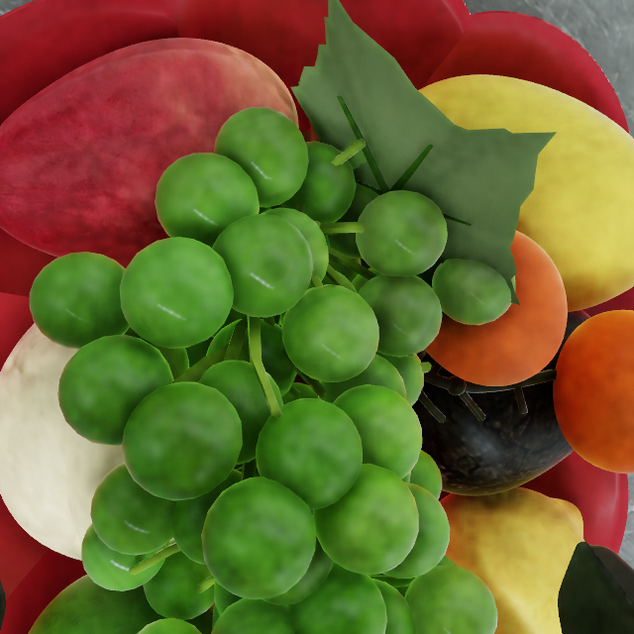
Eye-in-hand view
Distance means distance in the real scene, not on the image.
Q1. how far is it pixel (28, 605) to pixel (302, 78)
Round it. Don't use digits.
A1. fifteen centimetres

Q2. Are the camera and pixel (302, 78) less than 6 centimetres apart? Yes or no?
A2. no

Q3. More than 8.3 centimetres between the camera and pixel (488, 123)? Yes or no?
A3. yes

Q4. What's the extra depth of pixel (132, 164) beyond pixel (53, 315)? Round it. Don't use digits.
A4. four centimetres

